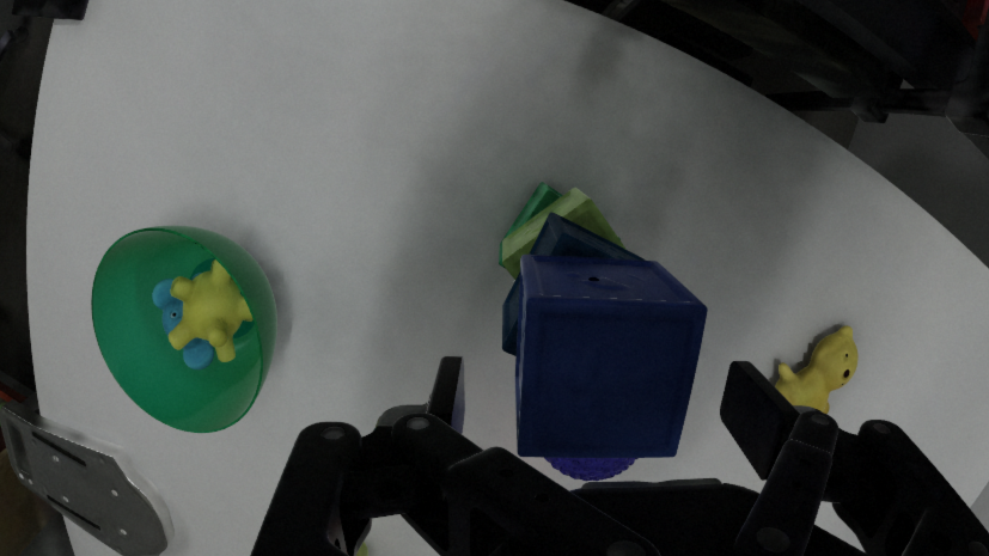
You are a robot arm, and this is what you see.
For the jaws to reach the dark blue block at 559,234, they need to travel 1 cm left, 4 cm up and 4 cm forward.
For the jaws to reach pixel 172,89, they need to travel 29 cm left, 13 cm up and 20 cm forward.
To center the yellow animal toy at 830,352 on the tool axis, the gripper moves 24 cm right and 7 cm down.
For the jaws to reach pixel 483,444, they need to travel 4 cm left, 17 cm down and 20 cm forward.
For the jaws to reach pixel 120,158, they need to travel 35 cm left, 9 cm up and 20 cm forward.
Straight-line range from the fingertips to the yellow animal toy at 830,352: 30 cm.
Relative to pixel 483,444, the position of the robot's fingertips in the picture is higher.
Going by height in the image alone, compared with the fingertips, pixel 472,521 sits lower.
